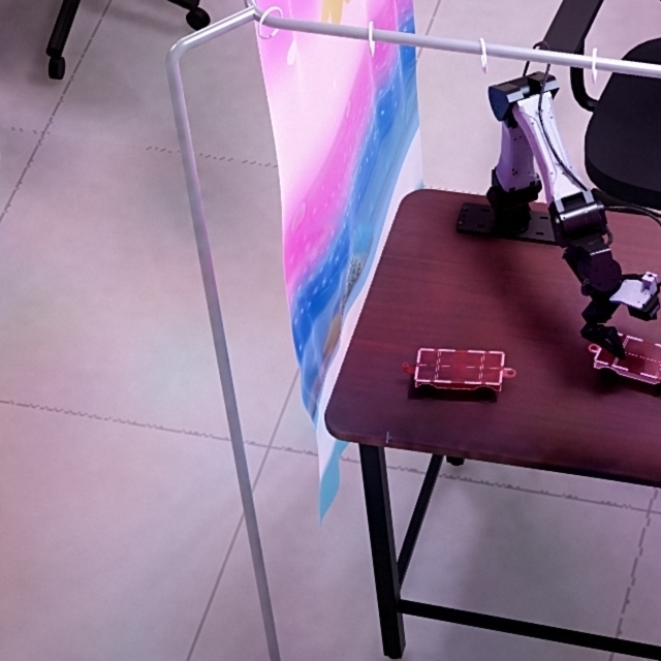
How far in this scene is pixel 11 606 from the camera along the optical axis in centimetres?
520.6

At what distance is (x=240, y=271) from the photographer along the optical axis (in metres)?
5.772

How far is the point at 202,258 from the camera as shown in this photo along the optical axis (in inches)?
160.69

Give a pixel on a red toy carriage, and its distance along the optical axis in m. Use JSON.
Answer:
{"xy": [438, 373], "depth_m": 4.484}

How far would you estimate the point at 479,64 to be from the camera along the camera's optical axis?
6.156 metres

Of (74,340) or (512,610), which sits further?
(74,340)

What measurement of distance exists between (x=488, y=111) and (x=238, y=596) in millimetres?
1462

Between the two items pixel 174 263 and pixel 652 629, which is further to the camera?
pixel 174 263

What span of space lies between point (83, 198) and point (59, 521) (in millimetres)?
932

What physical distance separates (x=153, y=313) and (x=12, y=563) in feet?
2.339

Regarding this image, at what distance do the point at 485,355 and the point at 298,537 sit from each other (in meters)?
0.910

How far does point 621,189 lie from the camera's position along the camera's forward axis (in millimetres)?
5201

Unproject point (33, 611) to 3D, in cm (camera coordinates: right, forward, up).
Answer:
(-59.2, 519.3, -56.1)

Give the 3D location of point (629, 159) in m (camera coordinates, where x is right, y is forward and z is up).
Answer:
(0.599, 5.223, 0.342)

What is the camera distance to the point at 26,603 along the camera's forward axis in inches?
205.06

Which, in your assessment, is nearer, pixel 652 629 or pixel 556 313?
pixel 556 313

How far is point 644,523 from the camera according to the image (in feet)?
17.101

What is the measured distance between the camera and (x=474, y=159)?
5.944 m
